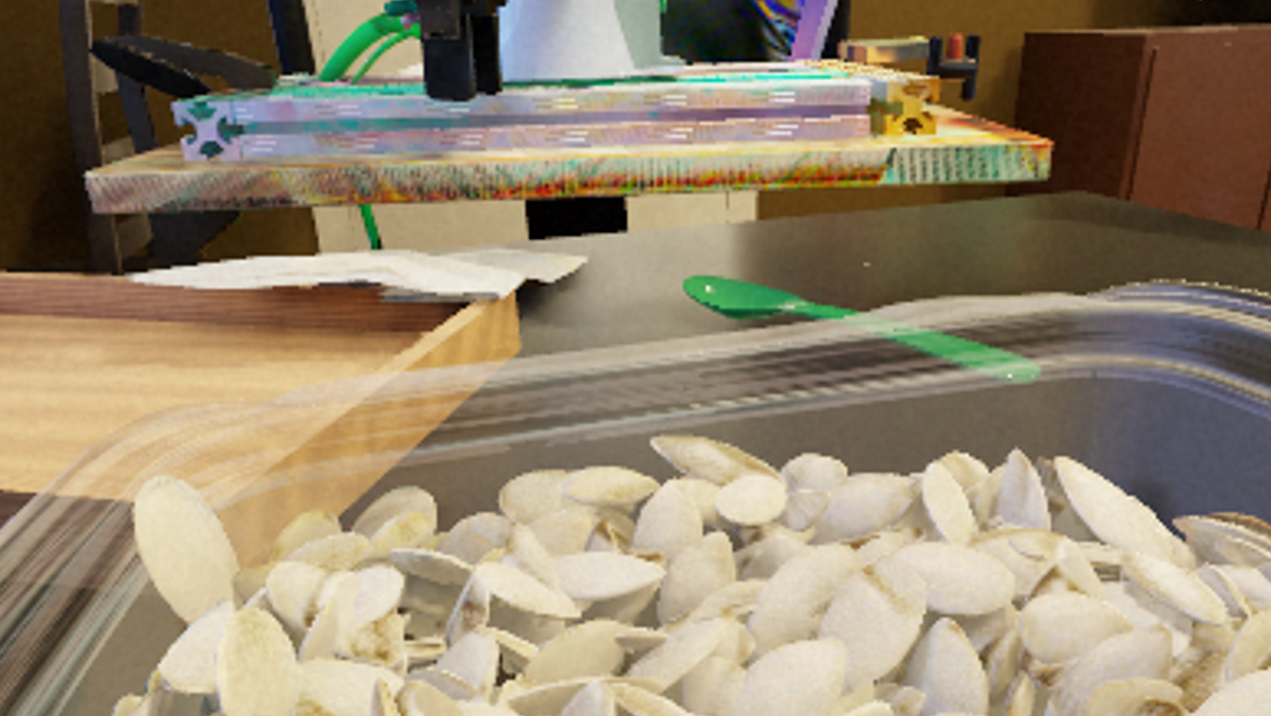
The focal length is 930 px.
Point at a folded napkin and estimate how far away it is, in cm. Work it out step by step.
Pixel: (369, 267)
Endpoints: (124, 275), (557, 275)
Span in pixels = 557 - 124 = 433 px
Real span ≈ 16.7 cm
Depth = focal length × real span / span in pixels = 930 × 16.7 / 433 = 35.9 cm
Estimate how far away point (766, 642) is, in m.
0.129
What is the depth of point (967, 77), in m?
0.753
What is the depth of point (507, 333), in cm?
35.6
